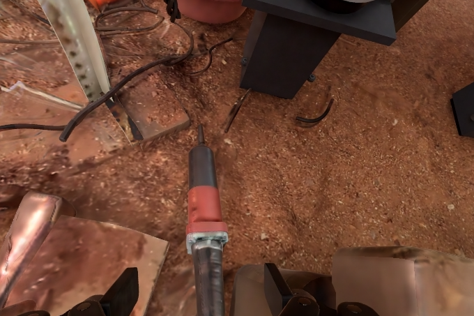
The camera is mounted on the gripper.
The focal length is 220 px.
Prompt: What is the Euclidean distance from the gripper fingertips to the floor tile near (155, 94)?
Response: The floor tile near (155, 94) is located 0.409 m from the end effector's fingertips.

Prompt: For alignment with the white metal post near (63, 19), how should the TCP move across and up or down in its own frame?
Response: Aligning the claw with the white metal post near (63, 19) in gripper coordinates takes 0.178 m left and 0.251 m up.

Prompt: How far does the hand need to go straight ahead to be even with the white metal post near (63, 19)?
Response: Measured along the approach axis, the fingertips are short of the white metal post near (63, 19) by 0.149 m.

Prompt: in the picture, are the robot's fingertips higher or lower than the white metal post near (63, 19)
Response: In the picture, the robot's fingertips appear lower than the white metal post near (63, 19).

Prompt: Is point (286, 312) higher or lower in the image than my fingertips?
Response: Point (286, 312) is lower in the image.

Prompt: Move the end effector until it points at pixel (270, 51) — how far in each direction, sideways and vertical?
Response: For a straight-on approach to pixel (270, 51), shift the end effector 0.115 m right and 0.286 m up.

